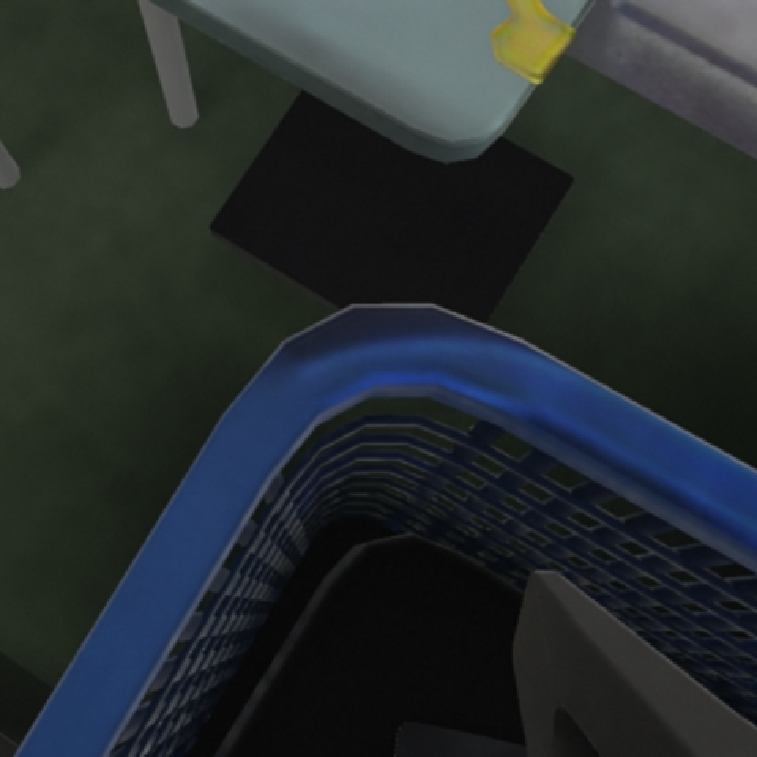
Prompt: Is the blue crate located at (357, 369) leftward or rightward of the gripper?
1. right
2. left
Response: 1

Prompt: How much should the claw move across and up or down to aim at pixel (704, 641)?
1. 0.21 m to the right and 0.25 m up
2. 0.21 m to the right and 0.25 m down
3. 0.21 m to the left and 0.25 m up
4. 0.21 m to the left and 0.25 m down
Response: 2

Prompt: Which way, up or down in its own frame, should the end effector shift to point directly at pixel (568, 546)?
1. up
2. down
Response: 2

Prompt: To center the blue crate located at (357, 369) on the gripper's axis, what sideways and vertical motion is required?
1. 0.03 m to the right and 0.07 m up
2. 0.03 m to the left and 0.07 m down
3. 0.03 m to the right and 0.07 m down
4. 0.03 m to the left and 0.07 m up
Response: 3

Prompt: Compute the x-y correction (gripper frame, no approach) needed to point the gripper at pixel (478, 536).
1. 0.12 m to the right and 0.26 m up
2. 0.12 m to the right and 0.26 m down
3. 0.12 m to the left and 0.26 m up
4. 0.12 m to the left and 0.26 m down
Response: 2

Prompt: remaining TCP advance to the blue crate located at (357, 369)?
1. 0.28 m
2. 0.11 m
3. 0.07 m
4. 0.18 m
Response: 4

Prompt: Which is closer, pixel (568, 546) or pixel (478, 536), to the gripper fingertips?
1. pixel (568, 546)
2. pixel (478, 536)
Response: 1

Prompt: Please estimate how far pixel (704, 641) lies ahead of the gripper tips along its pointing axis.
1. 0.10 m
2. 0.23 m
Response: 2

